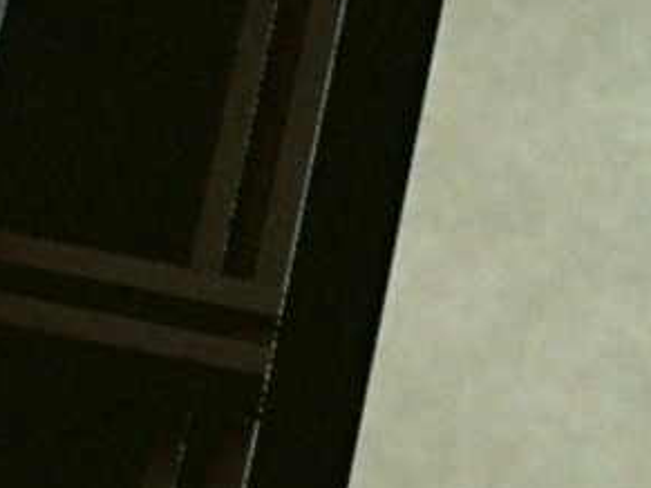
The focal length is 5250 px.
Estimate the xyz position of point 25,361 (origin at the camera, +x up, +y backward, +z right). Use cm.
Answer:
(-2.2, -99.7, -5.7)

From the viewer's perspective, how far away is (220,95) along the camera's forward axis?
1.057 metres

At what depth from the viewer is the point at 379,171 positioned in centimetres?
105.3

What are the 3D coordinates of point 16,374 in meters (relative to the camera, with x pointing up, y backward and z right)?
(-0.026, -1.025, -0.060)

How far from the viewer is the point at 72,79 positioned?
1055 millimetres

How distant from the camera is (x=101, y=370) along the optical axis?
0.997 meters

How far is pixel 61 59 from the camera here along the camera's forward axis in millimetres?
1057

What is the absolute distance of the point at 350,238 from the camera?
1045 millimetres

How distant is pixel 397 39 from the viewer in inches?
41.99

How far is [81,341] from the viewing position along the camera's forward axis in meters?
0.986

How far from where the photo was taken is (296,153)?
1030mm
